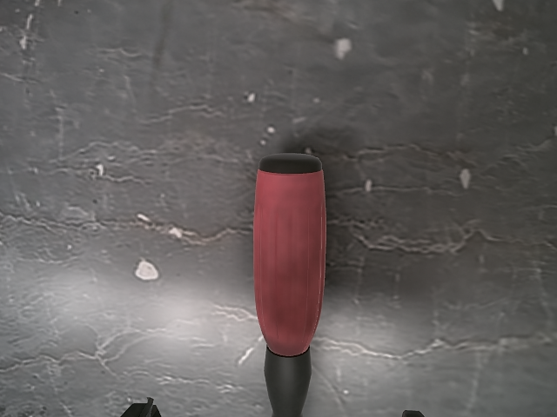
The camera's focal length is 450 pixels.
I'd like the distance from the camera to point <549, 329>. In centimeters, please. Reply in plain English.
Measured from the camera, point <549, 329> is 16.1 cm away.
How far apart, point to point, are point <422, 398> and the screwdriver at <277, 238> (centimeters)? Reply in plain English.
Point <422, 398> and the screwdriver at <277, 238> are 8.8 cm apart.
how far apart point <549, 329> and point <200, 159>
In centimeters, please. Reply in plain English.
The segment joining point <549, 329> and point <200, 159> has a length of 13.7 cm.
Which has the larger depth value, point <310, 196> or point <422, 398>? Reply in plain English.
Of point <310, 196> and point <422, 398>, the camera is farther from point <422, 398>.
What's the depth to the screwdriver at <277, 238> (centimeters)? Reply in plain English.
The screwdriver at <277, 238> is at a depth of 12.9 cm.
